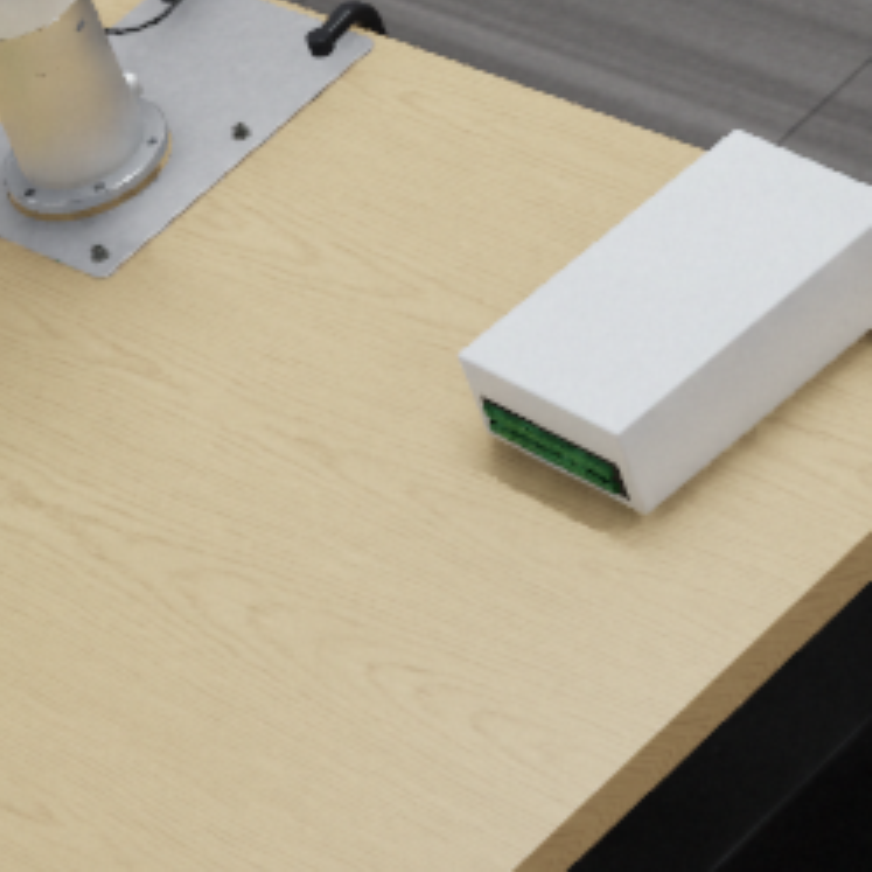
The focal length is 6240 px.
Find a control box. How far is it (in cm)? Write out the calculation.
Pixel: (726, 271)
Endpoints: (528, 454), (855, 182)
Apparent size = sqrt((855 - 528)**2 + (454 - 182)**2) = 425 px
Physical size ~ 28.0 cm
Distance from the camera = focal length * physical size / apparent size = 6240 * 28.0 / 425 = 411.1 cm
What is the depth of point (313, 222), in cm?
440.3
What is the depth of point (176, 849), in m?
3.937
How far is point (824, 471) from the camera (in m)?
3.997
